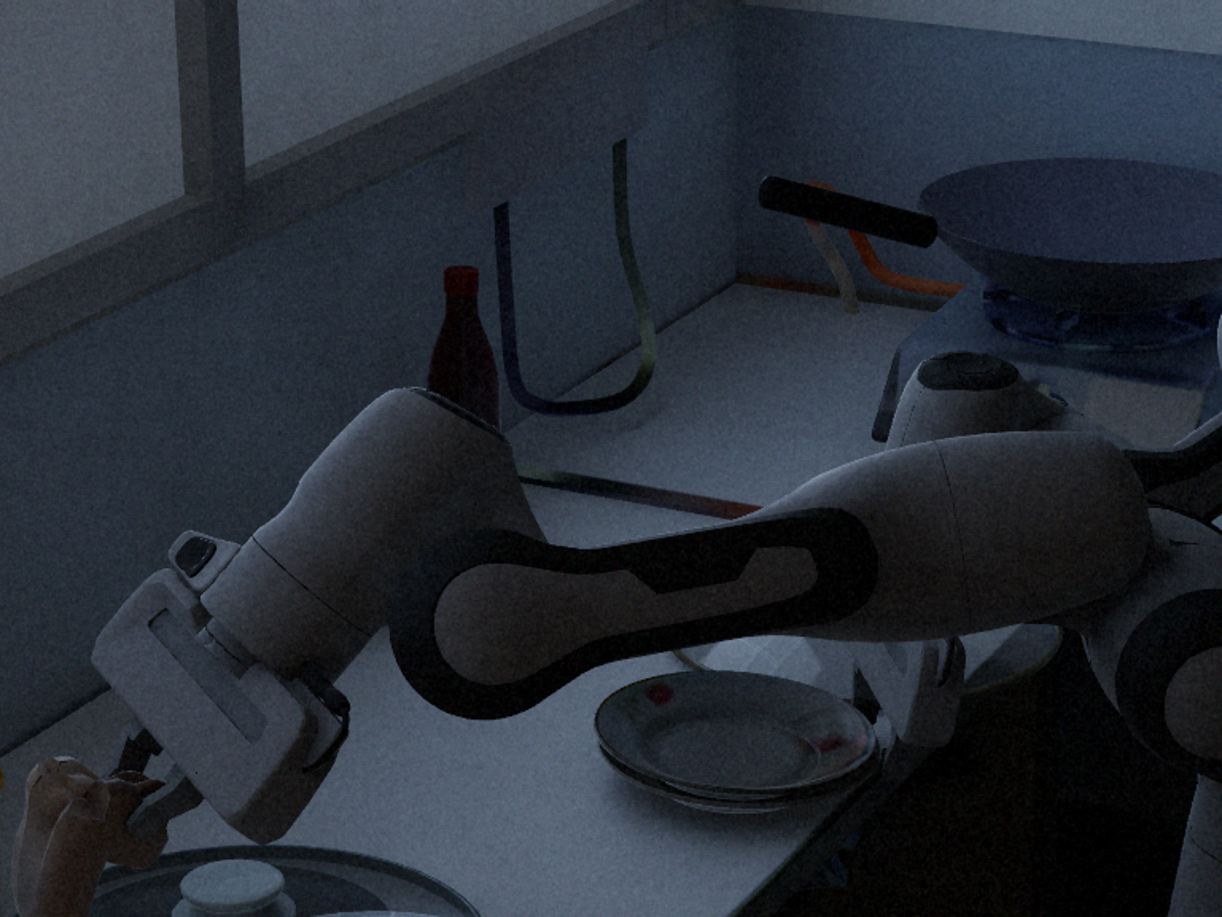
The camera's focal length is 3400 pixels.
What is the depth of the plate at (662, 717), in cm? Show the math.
Real size ≈ 20.3 cm
Edges: (596, 735), (876, 735)
Size in the image = 876 - 596 = 280 px
Distance = focal length × real size / size in the image = 3400 × 20.3 / 280 = 246.5 cm
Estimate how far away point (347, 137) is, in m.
2.705
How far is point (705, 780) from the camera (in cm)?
240.4
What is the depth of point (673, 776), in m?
2.409
